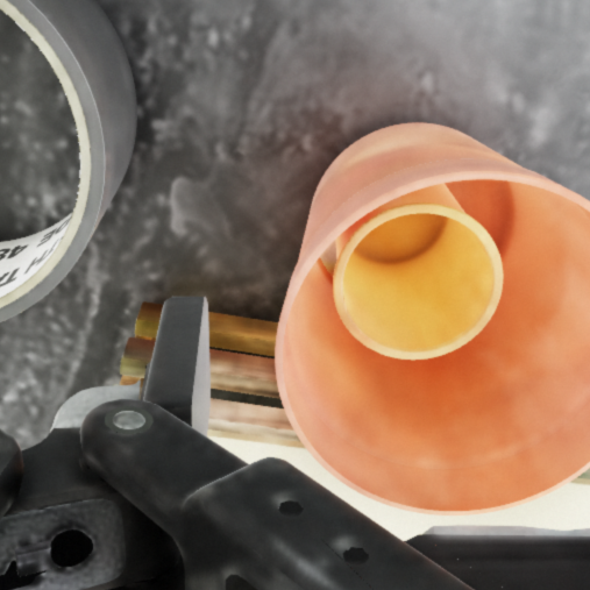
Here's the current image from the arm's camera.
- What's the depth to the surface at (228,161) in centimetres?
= 25.0
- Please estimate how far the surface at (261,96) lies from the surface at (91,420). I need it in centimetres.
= 14.6
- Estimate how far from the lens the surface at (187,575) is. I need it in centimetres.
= 10.0
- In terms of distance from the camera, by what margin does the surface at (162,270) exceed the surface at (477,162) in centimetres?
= 8.6
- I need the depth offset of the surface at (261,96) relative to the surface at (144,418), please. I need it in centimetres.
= 12.8
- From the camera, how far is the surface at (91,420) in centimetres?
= 11.4
